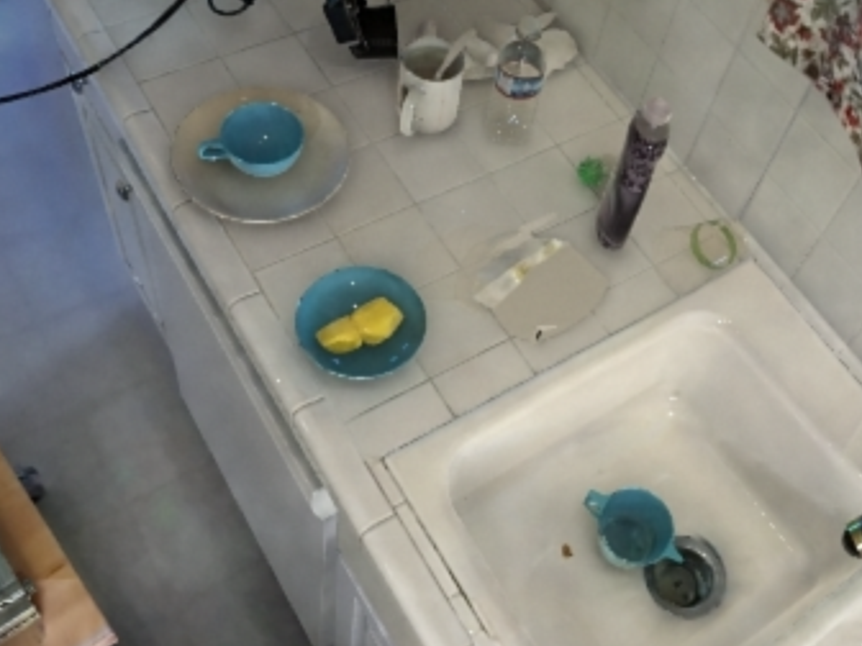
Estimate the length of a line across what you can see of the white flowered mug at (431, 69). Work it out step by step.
True size ≈ 12.6 cm
Edges: (431, 35), (431, 132)
Apparent size = 132 - 35 = 97 px
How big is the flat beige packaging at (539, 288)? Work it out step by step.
True size ≈ 12.9 cm
Edges: (502, 251), (574, 322)
Apparent size = sqrt((574 - 502)^2 + (322 - 251)^2) = 101 px
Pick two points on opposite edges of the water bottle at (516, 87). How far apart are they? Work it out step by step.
True size ≈ 6.2 cm
Edges: (492, 83), (540, 92)
Apparent size = sqrt((540 - 492)^2 + (92 - 83)^2) = 49 px
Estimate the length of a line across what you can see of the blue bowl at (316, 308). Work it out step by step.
True size ≈ 14.4 cm
Edges: (295, 323), (425, 323)
Apparent size = 425 - 295 = 130 px
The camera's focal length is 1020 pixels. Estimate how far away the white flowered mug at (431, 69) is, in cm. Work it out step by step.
Depth = focal length * true size / apparent size = 1020 * 12.6 / 97 = 132.5 cm
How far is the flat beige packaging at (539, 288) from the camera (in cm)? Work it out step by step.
Depth = focal length * true size / apparent size = 1020 * 12.9 / 101 = 130.3 cm
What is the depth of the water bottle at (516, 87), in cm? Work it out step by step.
Depth = focal length * true size / apparent size = 1020 * 6.2 / 49 = 129.1 cm
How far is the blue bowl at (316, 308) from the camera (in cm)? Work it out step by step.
Depth = focal length * true size / apparent size = 1020 * 14.4 / 130 = 113.0 cm
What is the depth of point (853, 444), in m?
1.22
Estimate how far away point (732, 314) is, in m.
1.30
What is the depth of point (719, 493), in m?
1.38
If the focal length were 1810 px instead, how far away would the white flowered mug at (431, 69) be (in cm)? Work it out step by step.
Depth = focal length * true size / apparent size = 1810 * 12.6 / 97 = 235.1 cm
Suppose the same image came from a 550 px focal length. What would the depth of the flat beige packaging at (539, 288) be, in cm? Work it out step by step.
Depth = focal length * true size / apparent size = 550 * 12.9 / 101 = 70.2 cm
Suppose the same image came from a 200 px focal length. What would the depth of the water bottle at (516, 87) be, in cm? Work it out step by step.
Depth = focal length * true size / apparent size = 200 * 6.2 / 49 = 25.3 cm
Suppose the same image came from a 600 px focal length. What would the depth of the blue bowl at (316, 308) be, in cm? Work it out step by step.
Depth = focal length * true size / apparent size = 600 * 14.4 / 130 = 66.5 cm
